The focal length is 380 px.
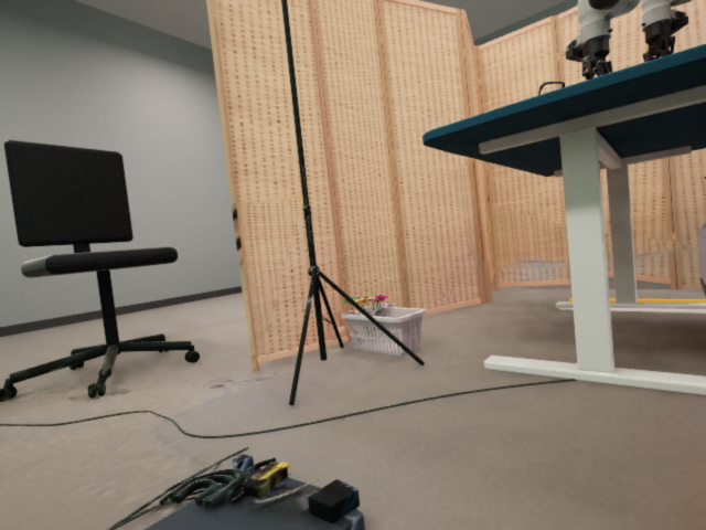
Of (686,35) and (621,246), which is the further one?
(686,35)

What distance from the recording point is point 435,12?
2198 mm

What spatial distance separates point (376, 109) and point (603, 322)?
1.468 m

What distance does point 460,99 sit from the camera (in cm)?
227.5

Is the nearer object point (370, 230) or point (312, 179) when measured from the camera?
point (312, 179)

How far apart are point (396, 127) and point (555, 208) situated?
4.104ft

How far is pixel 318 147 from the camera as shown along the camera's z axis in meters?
1.666

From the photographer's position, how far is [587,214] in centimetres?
100.1

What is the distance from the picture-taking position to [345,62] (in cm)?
183.8

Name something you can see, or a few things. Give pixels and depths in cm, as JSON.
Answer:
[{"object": "office chair", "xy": [120, 261], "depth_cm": 147.1}, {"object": "small yellow black block", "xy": [277, 469], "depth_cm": 68.3}, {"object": "black tripod", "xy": [317, 285], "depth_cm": 131.6}]

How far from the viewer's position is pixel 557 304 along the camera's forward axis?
1973mm

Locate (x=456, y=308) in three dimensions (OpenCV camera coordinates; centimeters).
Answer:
(60.3, 25.5, 224.9)

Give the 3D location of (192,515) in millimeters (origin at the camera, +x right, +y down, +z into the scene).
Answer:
(-256, 399, 614)

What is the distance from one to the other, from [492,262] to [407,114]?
1.275m

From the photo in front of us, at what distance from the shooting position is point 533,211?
263.0cm

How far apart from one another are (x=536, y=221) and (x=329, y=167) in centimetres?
165.0

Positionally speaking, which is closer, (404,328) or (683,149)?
(404,328)

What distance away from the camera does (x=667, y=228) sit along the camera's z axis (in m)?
2.149
